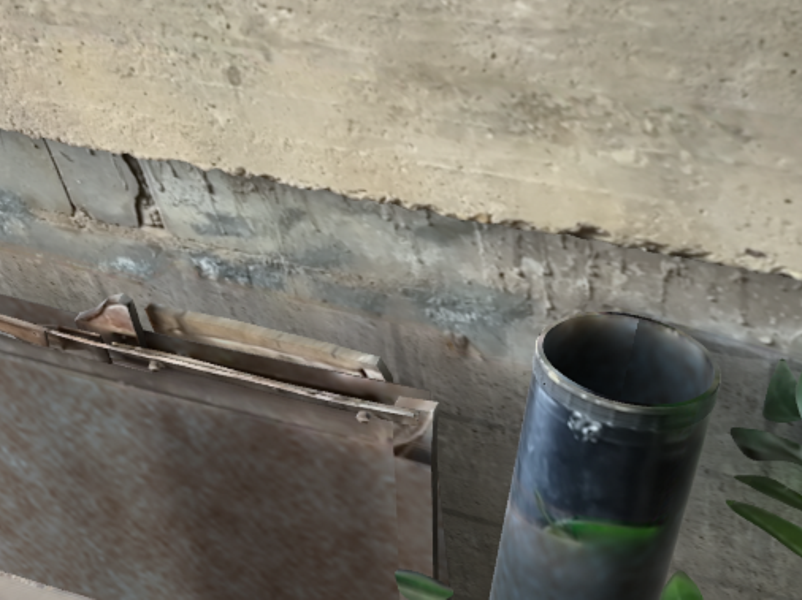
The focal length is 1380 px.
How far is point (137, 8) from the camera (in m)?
1.23
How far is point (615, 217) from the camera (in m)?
1.16
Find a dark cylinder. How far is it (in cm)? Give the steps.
Position in the image: (623, 483)
Endpoints: (518, 449), (694, 481)
Apparent size = √((694 − 518)² + (481 − 449)²) = 179 px
Actual size ≈ 16.2 cm
Depth = focal length × actual size / apparent size = 1380 × 16.2 / 179 = 124.9 cm
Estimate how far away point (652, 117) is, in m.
1.07
